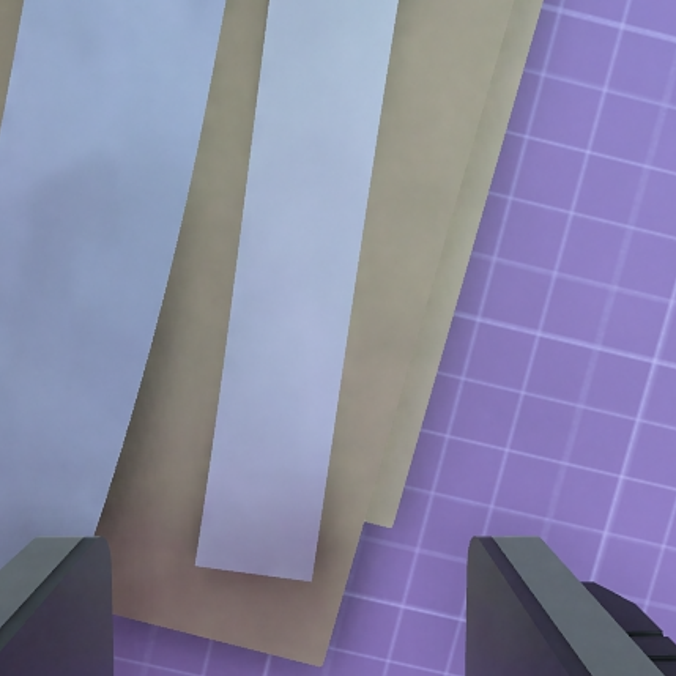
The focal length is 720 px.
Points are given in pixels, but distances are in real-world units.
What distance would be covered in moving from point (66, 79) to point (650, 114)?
0.091m

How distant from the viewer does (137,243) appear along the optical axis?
4.30 inches

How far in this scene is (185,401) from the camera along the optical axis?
0.114 m

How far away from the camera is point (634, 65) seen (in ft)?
0.380

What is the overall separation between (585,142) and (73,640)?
10.1cm

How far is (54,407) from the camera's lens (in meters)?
0.107

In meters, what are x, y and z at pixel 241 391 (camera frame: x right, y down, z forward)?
(-0.015, 0.008, 0.113)

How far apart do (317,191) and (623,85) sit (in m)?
0.052

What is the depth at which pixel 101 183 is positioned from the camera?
109 mm

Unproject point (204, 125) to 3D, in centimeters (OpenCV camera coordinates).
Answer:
(-2.0, -3.2, 10.9)

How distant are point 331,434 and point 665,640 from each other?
0.194 ft

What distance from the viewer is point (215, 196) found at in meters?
0.111

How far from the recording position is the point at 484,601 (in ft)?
0.243

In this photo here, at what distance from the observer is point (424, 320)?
0.116m
